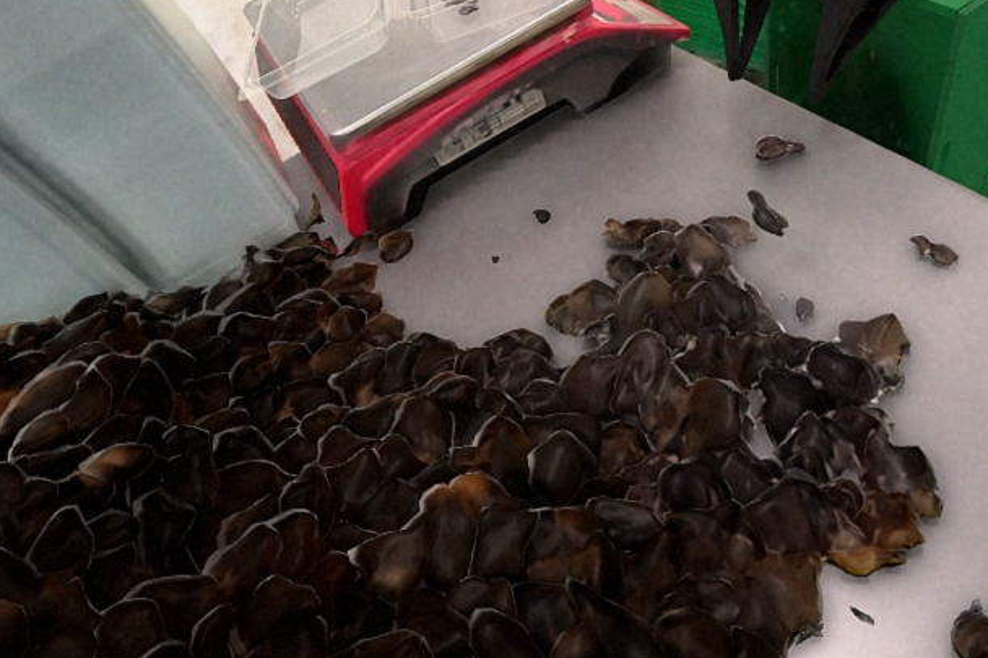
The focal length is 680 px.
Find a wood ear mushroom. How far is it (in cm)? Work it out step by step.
Location: (891, 507)
Edge pixels: (882, 549), (905, 494)
Size in pixels = sqrt((905 - 882)**2 + (549 - 494)**2) = 60 px
Physical size ~ 2.9 cm
Distance from the camera = focal length * physical size / size in pixels = 680 * 2.9 / 60 = 32.9 cm
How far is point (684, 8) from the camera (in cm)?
173.6
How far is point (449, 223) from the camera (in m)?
0.550
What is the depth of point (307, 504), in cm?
35.1
